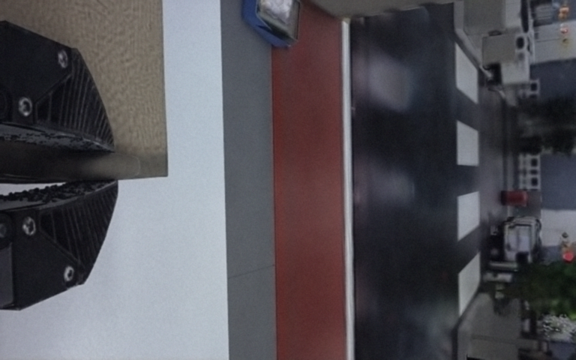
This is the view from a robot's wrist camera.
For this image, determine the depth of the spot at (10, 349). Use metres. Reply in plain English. From where the picture was taken, the spot at (10, 349) is about 0.277 meters away.
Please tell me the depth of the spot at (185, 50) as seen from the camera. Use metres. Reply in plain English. From where the picture was taken, the spot at (185, 50) is about 0.408 meters away.
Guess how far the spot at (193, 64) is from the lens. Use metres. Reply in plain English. The range from the camera to the spot at (193, 64) is 0.416 meters.
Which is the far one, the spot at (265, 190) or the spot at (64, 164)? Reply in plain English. When the spot at (265, 190) and the spot at (64, 164) are compared by camera distance, the farther is the spot at (265, 190).
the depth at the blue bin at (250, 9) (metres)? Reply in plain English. The camera is separated from the blue bin at (250, 9) by 1.920 meters.
